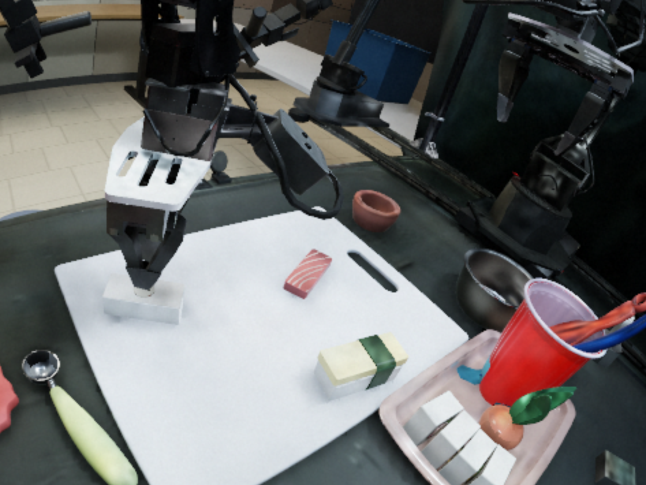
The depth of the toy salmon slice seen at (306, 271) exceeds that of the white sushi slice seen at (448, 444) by 156 mm.
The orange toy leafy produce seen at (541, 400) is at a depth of 280 mm.
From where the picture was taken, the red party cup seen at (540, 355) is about 308 mm away.
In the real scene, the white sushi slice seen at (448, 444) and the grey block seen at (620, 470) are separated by 241 mm, point to point.
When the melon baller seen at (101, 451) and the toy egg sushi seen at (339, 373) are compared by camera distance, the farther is the toy egg sushi.
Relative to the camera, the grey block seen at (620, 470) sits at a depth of 310 mm.
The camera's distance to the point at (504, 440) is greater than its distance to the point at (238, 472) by 50 mm.
